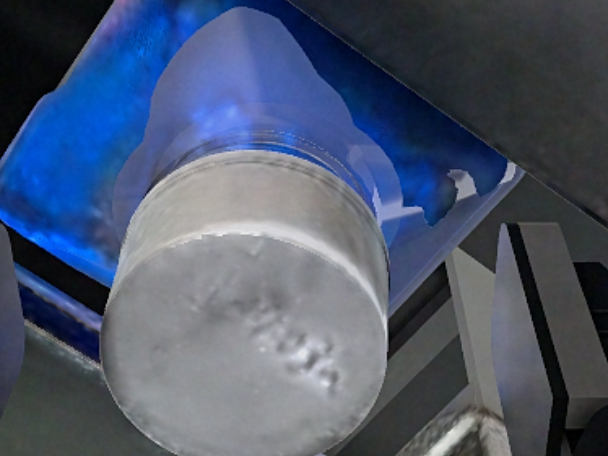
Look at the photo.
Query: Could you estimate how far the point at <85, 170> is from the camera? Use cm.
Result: 18.6 cm.
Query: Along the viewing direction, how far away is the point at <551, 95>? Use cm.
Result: 16.8 cm.
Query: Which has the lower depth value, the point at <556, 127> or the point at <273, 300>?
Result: The point at <273, 300>.
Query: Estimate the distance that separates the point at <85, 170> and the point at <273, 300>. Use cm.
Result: 5.5 cm.
